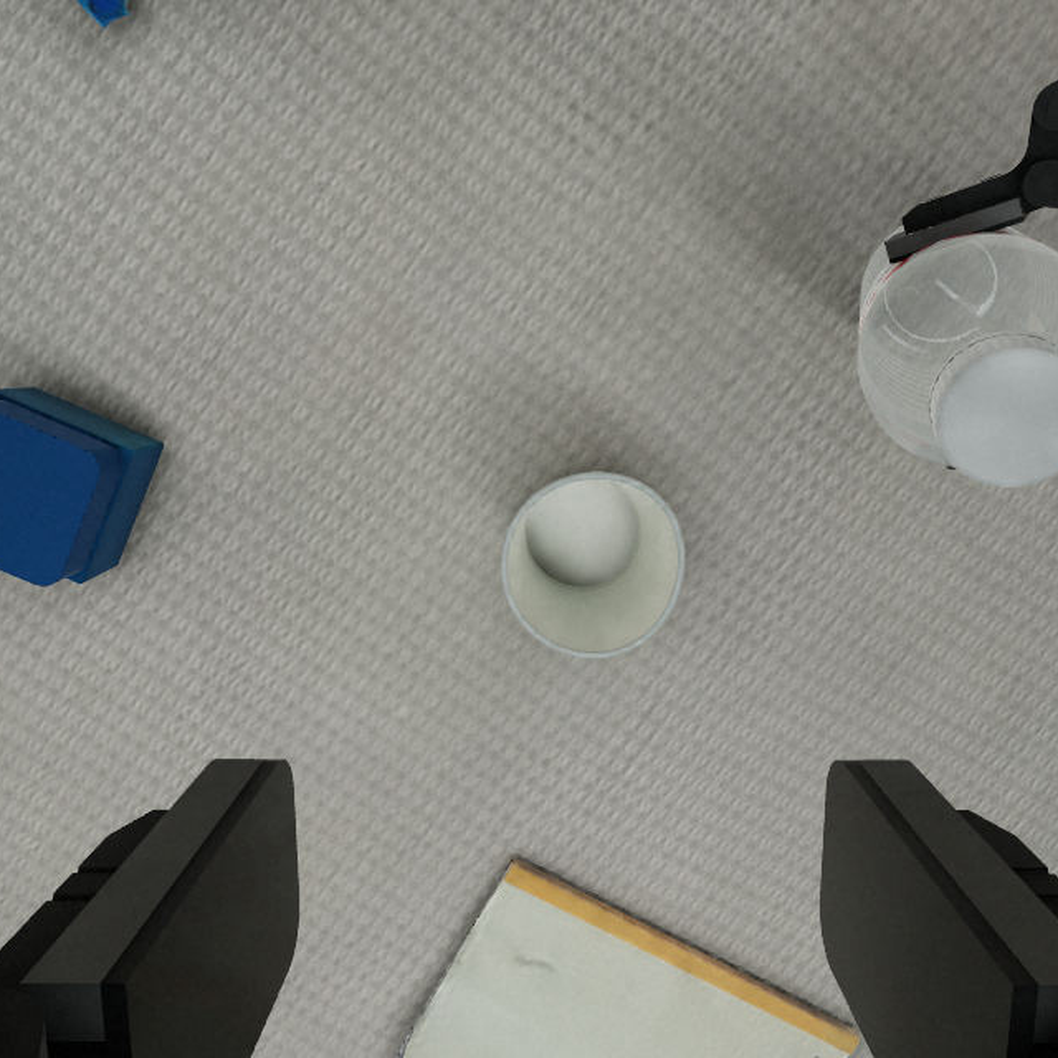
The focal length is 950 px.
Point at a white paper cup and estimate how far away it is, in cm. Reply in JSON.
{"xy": [619, 569], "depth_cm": 43.8}
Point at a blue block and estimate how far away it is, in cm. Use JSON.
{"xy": [70, 509], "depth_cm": 37.5}
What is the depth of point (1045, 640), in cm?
45.6
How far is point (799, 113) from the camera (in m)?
0.411
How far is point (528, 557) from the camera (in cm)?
42.6
